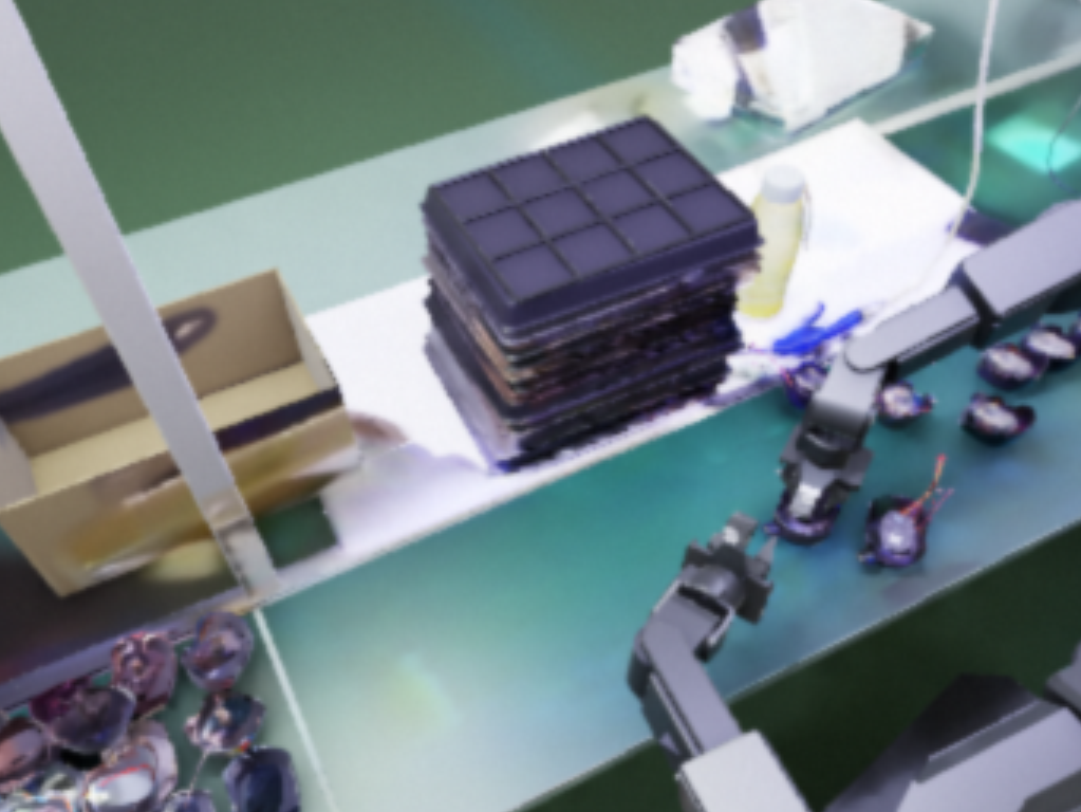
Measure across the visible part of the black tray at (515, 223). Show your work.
Physical span ≈ 36.0 cm
Edges: (456, 263), (716, 174)
Apparent span = √((716 - 456)² + (263 - 174)²) = 275 px
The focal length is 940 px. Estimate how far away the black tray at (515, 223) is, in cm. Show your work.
Depth = focal length × physical span / apparent span = 940 × 36.0 / 275 = 123.1 cm
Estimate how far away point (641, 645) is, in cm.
93.2
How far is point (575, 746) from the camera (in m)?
1.112
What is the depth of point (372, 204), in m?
1.751
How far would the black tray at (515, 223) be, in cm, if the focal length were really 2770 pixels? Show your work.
Depth = focal length × physical span / apparent span = 2770 × 36.0 / 275 = 362.6 cm
